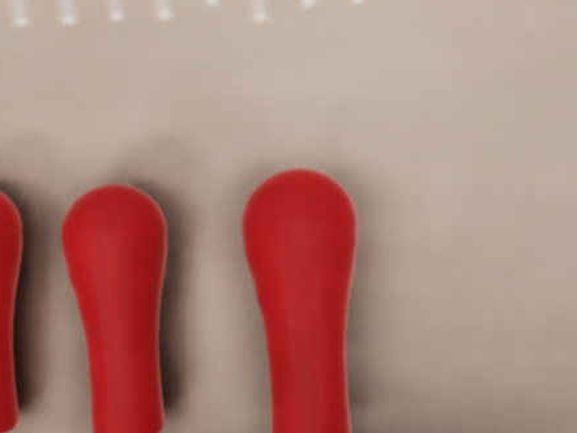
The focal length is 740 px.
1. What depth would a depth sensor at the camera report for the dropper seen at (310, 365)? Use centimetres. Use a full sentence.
The z-distance from the camera to the dropper seen at (310, 365) is 9.4 cm.
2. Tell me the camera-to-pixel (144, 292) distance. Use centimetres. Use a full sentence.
The distance from the camera to pixel (144, 292) is 10.7 cm.
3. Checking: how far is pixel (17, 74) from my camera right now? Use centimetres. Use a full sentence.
Seen from the camera, pixel (17, 74) lies at a depth of 12.0 cm.
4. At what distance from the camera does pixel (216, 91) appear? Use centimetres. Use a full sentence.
Seen from the camera, pixel (216, 91) lies at a depth of 12.0 cm.
